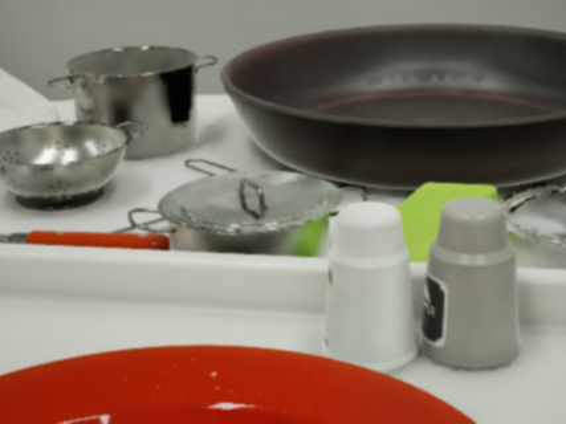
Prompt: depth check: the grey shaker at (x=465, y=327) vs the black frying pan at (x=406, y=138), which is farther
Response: the black frying pan

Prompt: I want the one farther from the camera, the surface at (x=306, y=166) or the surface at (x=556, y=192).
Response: the surface at (x=306, y=166)

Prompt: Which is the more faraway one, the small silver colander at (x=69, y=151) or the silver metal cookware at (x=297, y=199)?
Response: the small silver colander

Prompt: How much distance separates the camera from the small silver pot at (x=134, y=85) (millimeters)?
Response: 839 mm

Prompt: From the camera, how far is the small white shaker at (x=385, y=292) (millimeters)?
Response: 521 mm

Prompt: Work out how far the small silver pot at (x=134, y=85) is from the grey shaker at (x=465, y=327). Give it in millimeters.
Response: 391 mm

